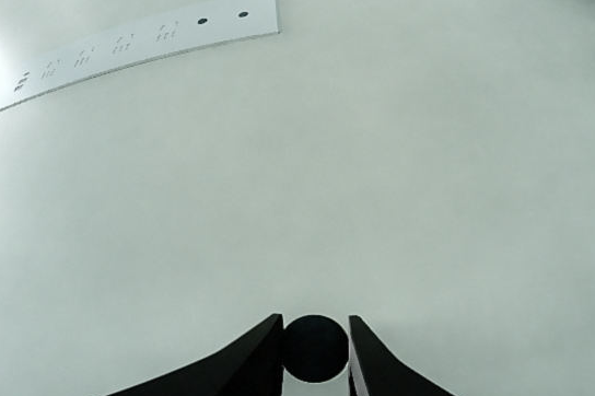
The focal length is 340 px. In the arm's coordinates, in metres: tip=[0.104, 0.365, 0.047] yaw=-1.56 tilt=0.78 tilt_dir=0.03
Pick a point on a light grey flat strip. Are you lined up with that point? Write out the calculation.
Light grey flat strip: at (138, 34)
Where the gripper would land, going straight down: (317, 333)
Error right in the picture ~ -0.159 m
Error up in the picture ~ 0.208 m
Picture right, in the arm's axes = (cos(yaw), sin(yaw)) = (cos(-1.56), sin(-1.56)) = (0.011, -1.000)
Picture up, in the arm's axes = (-sin(yaw), cos(yaw)) = (1.000, 0.011)
Move = error right * picture right + error up * picture up = -0.159 * (0.011, -1.000) + 0.208 * (1.000, 0.011) = (0.206, 0.161) m
New position = tip + move = (0.104, 0.365) + (0.206, 0.161) = (0.310, 0.526) m
Distance to move = sqrt(0.206**2 + 0.161**2) = 0.261 m
Lined up (within 0.02 m)? 0.261 >= 0.02, so no
